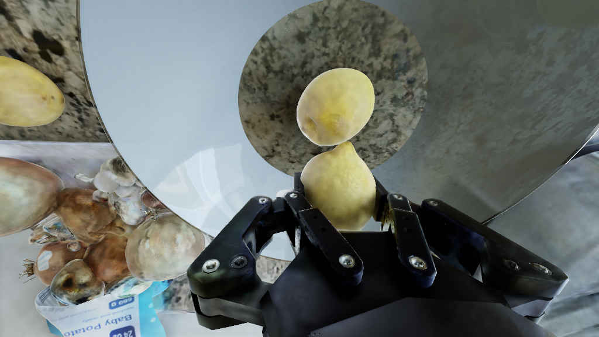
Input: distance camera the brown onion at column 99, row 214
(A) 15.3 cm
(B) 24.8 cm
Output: (B)
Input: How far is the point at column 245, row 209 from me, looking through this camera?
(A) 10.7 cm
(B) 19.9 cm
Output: (A)
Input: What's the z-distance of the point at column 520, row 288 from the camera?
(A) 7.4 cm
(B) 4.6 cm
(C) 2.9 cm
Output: (A)
